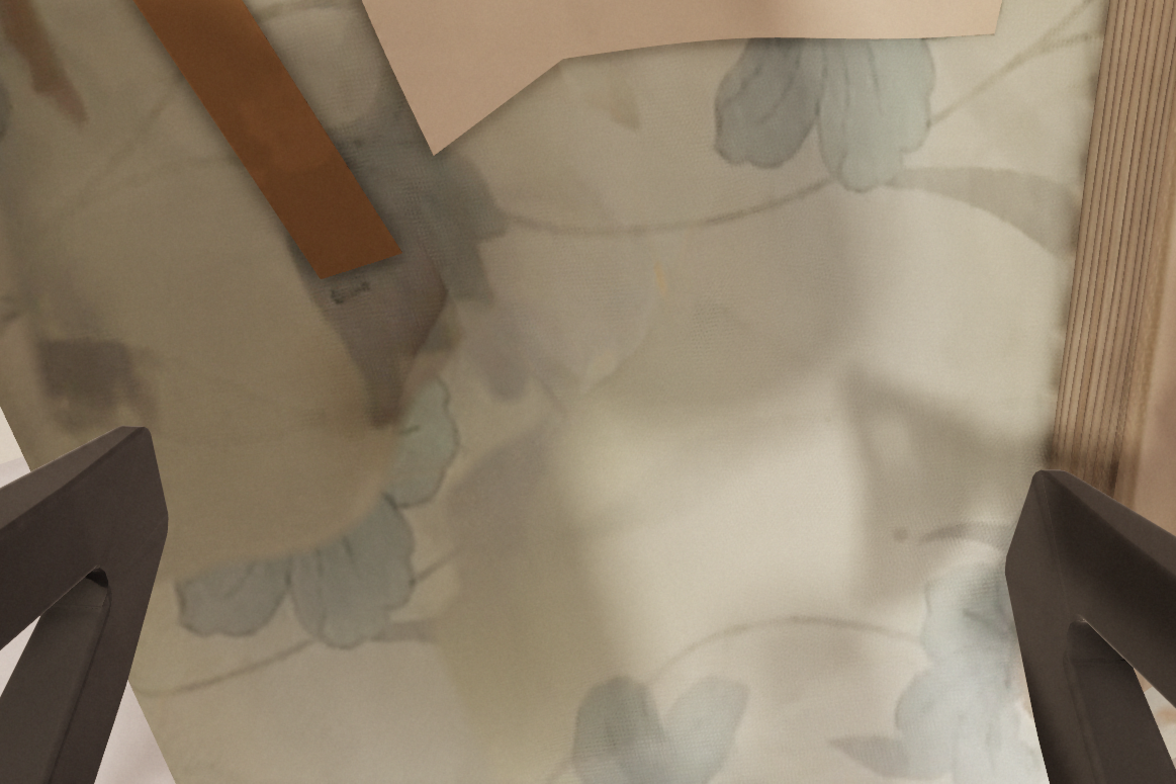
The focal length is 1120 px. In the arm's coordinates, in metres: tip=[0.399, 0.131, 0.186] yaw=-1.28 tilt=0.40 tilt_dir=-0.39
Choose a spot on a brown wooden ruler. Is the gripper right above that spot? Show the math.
Brown wooden ruler: at (315, 201)
Spot straight below the gripper: (393, 168)
Gap right in the image ≈ -0.023 m
Gap up in the image ≈ -0.010 m
Image right, in the arm's axes = (cos(yaw), sin(yaw)) = (cos(-1.28), sin(-1.28)) = (0.287, -0.958)
Image up, in the arm's axes = (-sin(yaw), cos(yaw)) = (0.958, 0.287)
Move = gap right × image right + gap up × image up = -0.023 × (0.287, -0.958) + (-0.010) × (0.958, 0.287) = (-0.016, 0.019) m
Target = tip + move = (0.399, 0.131) + (-0.016, 0.019) = (0.383, 0.150) m
Length of the move = √((-0.016)² + 0.019²) = 0.025 m
Lined up (within 0.02 m)? 0.025 ≥ 0.02, so no
